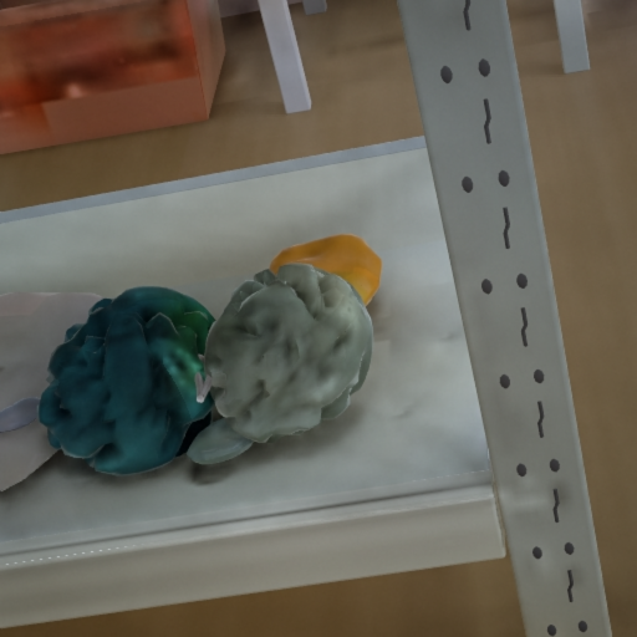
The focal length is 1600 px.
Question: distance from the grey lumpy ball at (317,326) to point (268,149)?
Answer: ~172.5cm.

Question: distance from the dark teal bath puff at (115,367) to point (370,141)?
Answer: ~165.3cm.

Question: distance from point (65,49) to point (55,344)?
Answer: ~170.5cm.

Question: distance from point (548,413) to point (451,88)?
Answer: ~19.7cm.

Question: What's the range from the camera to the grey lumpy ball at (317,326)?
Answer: ~93.5cm.

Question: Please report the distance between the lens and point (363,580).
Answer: ~165.2cm.

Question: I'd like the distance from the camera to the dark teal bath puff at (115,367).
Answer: ~96.6cm.

